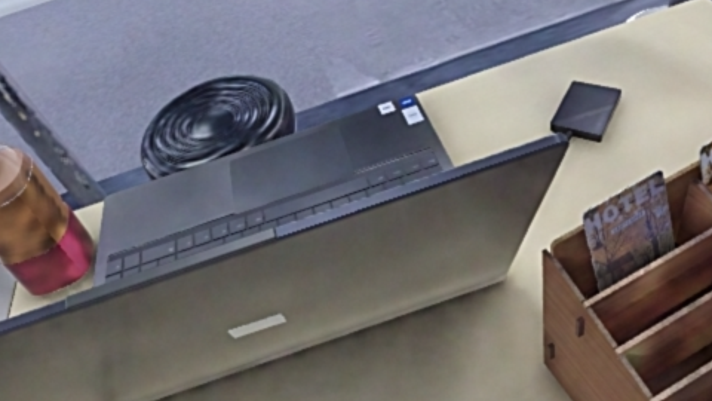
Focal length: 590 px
Which one's further back, point (230, 192) or the grey laptop at (238, 300)?
Answer:
Point (230, 192).
Which one's further back, point (255, 63) or point (60, 377)?
Answer:
Point (255, 63).
Which one's further back, point (163, 300) or point (502, 137)?
Answer:
Point (502, 137).
Which one's further back, point (422, 271) or point (31, 275)?
Answer:
Point (31, 275).
